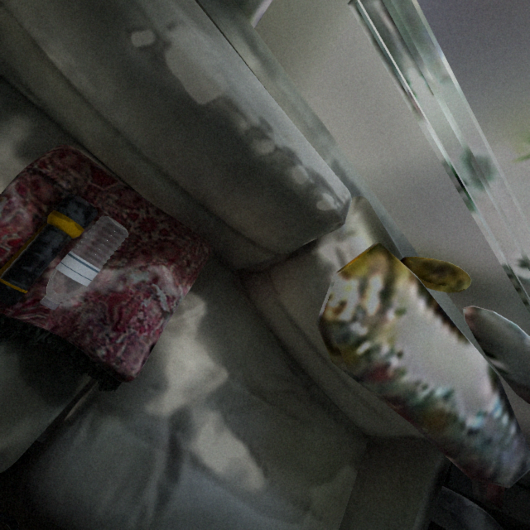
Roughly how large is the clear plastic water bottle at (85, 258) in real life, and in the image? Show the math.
Physical span ≈ 18.4 cm
Edges: (50, 300), (118, 222)
Span in pixels = sqrt((118 - 50)^2 + (300 - 222)^2) = 103 px
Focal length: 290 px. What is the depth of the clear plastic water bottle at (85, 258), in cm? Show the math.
Depth = focal length * physical span / span in pixels = 290 * 18.4 / 103 = 51.8 cm
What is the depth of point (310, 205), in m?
0.567
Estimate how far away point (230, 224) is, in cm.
68.3
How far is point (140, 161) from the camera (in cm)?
64.2
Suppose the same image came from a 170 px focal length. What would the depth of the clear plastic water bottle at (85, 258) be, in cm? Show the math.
Depth = focal length * physical span / span in pixels = 170 * 18.4 / 103 = 30.4 cm
